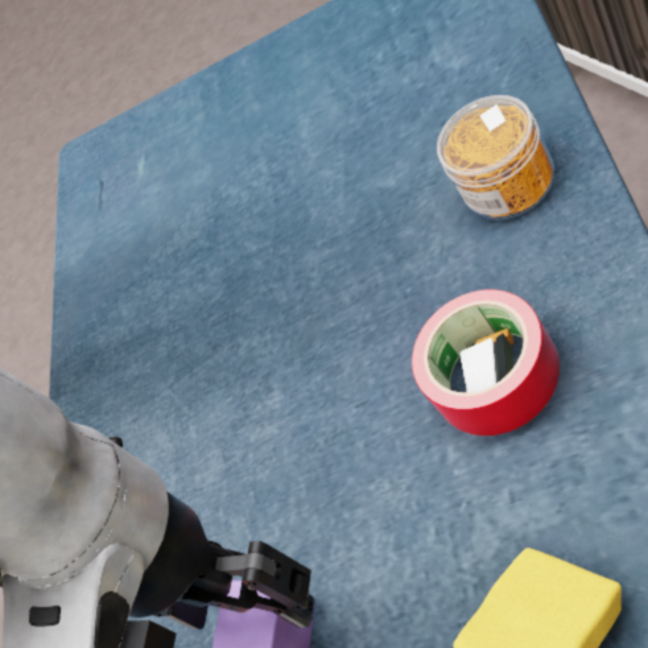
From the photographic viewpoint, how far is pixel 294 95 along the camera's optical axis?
3.496ft

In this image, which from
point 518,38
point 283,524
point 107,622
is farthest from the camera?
point 518,38

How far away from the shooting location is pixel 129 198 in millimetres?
1112

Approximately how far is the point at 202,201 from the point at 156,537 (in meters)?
0.555

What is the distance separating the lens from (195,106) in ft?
3.754

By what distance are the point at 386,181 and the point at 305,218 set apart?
0.284 ft

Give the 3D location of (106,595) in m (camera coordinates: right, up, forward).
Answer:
(-0.114, -0.142, 0.521)

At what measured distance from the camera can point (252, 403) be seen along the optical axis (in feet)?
2.843

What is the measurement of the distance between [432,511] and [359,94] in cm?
47.3

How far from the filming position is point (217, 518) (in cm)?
82.0

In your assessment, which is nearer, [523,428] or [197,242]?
[523,428]

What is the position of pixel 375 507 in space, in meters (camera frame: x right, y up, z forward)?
(0.039, -0.139, 0.752)

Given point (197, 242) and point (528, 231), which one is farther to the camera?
point (197, 242)

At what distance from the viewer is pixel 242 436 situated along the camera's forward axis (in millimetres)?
853

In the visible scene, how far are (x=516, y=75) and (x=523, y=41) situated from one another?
0.044m

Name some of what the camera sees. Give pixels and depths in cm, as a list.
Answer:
- yellow sponge [544,644]: 58.0 cm
- red tape roll [437,341]: 75.7 cm

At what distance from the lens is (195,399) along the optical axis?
902 mm

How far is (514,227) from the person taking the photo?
2.716ft
